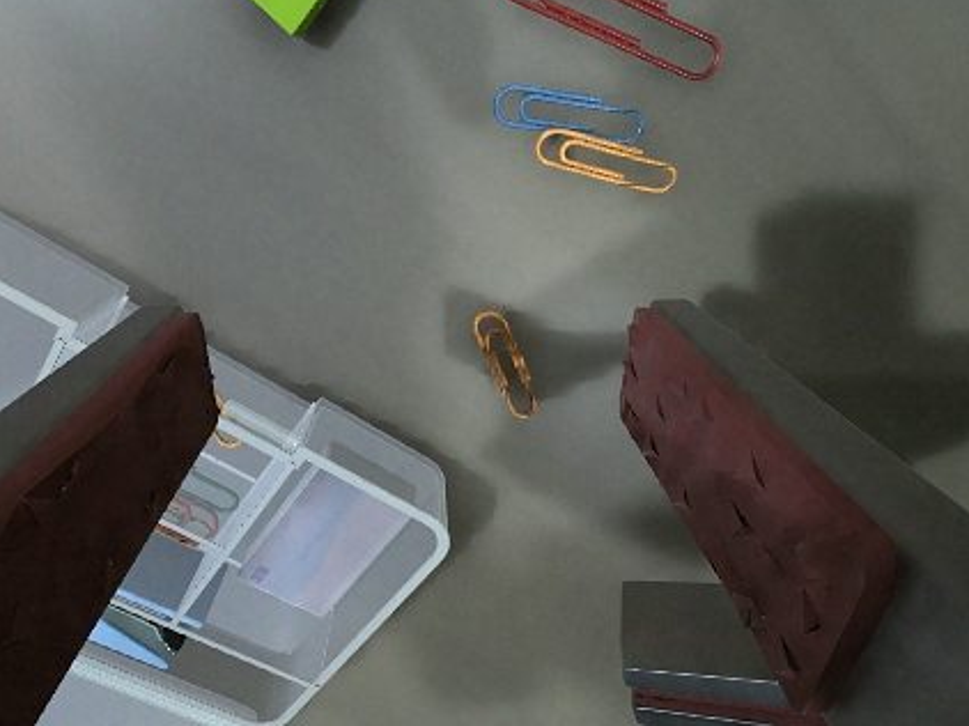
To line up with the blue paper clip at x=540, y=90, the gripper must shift right.
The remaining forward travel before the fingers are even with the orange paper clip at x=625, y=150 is 2 inches.
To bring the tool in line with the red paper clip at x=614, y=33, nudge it right.
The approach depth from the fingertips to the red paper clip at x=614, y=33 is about 2 inches.
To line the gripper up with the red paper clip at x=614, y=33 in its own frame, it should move 2 inches to the right and 2 inches up.
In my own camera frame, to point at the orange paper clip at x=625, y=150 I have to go up.
